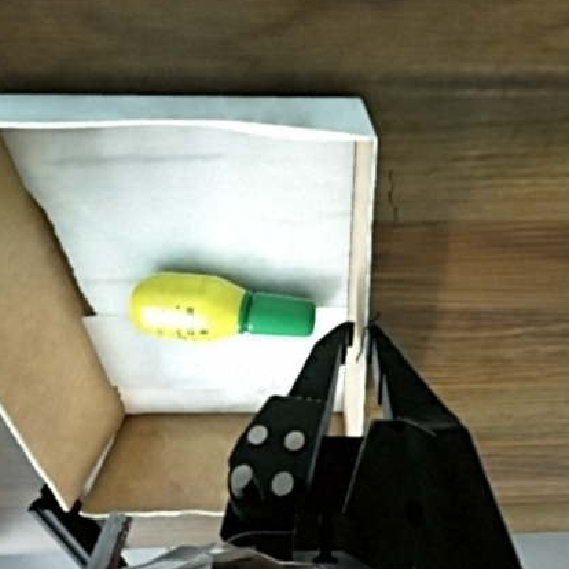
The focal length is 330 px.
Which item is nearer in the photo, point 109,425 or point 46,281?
point 46,281

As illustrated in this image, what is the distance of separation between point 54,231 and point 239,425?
178 mm

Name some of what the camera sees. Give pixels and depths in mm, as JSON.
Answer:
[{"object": "yellow bottle", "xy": [204, 304], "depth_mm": 187}]

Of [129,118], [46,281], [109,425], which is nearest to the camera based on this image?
[129,118]

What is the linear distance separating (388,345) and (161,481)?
0.192 meters

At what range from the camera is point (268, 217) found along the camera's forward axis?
0.177 m

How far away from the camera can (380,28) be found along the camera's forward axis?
116mm

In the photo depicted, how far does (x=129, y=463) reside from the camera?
0.903 ft

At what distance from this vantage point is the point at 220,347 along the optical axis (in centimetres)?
24.3

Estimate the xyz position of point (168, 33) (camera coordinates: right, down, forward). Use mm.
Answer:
(-48, -111, 133)

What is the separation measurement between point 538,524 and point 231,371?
0.388 m

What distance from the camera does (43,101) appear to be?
0.450 ft

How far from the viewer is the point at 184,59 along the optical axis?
0.139 metres

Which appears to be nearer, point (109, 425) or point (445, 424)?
point (445, 424)

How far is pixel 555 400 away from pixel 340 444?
258mm

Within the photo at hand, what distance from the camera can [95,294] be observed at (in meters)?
0.226

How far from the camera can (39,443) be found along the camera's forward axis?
225 mm

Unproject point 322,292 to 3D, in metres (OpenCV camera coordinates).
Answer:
(0.028, -0.001, 0.205)
